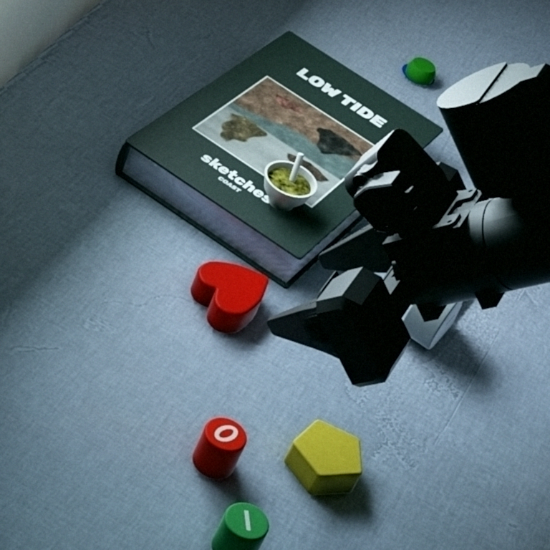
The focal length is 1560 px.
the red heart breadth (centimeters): 5.0
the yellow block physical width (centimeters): 4.9
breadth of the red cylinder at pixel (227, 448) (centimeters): 2.8
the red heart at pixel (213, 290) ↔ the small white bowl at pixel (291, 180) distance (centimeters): 11.6
